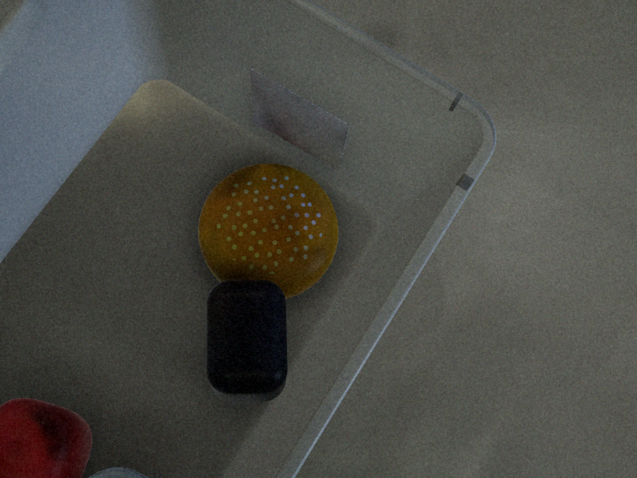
[request] Estimate how far from the lens pixel 536,470 is. (in cm) Leave out the unit.
[reply] 43.6
[request] Pixel 403,476 from the black toy near 231,354, distance in cm? Leave out the unit.
[reply] 11.0
[request] Along the viewing direction, how far away is the orange toy near 265,226 in cm? Leave out the unit.
[reply] 42.9
[request] Distance of the orange toy near 265,226 relative to pixel 609,301 in cm? Leave out the unit.
[reply] 18.5
